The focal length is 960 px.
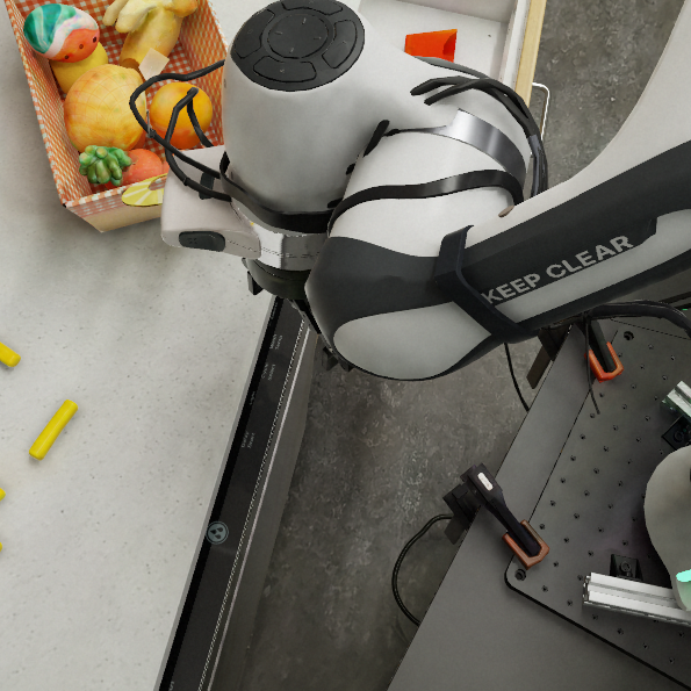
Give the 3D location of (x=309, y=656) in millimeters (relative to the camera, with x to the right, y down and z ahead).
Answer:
(-57, 497, 1604)

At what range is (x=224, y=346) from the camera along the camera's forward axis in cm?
86.6

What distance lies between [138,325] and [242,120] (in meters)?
0.399

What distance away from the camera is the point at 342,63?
479mm

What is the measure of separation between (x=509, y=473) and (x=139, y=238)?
425mm

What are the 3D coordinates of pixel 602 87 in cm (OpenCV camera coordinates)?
(57.1, -57.3, 208.6)

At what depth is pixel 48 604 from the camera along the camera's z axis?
777 millimetres

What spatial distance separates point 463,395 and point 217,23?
104.4 cm

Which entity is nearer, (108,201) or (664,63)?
(664,63)

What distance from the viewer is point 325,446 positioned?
5.710 ft

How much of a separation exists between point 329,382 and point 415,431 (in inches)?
7.12

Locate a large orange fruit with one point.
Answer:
[98, 134]

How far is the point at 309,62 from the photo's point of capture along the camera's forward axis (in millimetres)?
479

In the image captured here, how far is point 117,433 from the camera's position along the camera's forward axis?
832 mm

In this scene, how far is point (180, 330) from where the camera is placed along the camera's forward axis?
2.857 feet

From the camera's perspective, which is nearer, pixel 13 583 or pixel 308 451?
pixel 13 583

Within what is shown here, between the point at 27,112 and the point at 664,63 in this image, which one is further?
the point at 27,112

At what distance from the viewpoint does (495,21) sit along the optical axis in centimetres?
123.3
